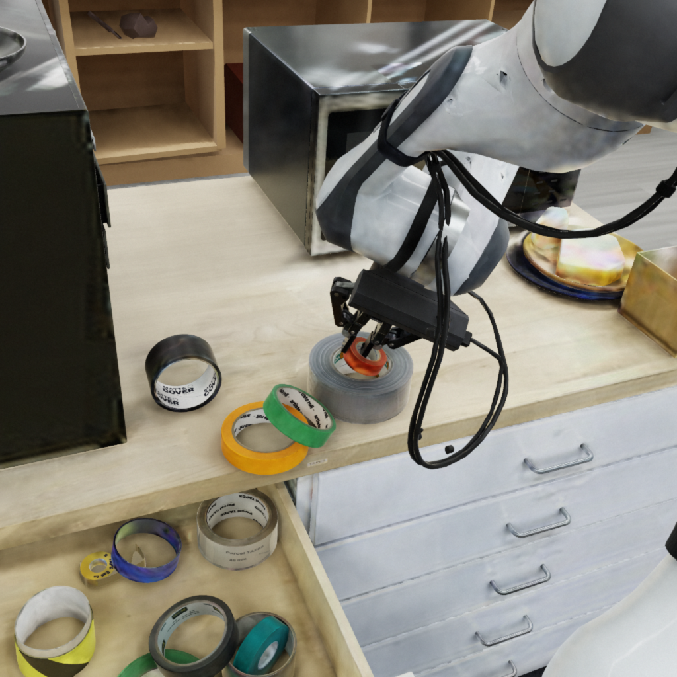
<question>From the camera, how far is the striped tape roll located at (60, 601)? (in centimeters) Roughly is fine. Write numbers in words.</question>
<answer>eighty-nine centimetres</answer>
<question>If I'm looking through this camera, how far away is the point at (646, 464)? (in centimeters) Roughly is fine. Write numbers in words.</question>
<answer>one hundred twenty-seven centimetres</answer>
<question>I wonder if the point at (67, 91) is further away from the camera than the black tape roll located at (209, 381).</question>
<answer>no</answer>
